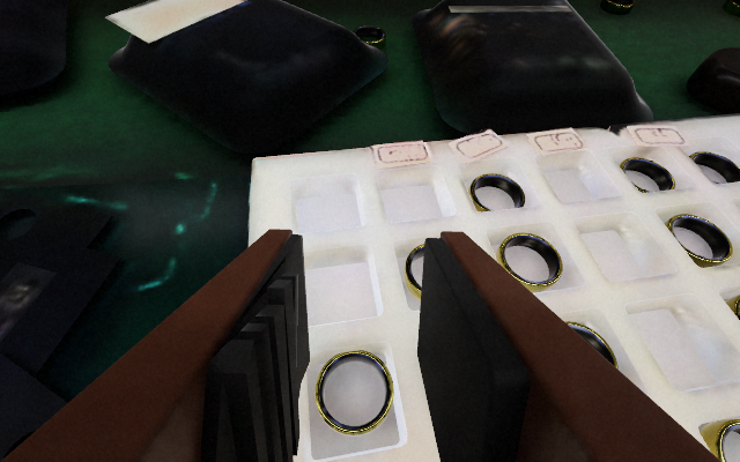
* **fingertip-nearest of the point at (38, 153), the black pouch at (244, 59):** the black pouch at (244, 59)
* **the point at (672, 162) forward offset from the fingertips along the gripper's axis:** 4 inches
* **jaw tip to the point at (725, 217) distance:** 6 inches
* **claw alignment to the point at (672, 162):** 5 inches right and 1 inch up
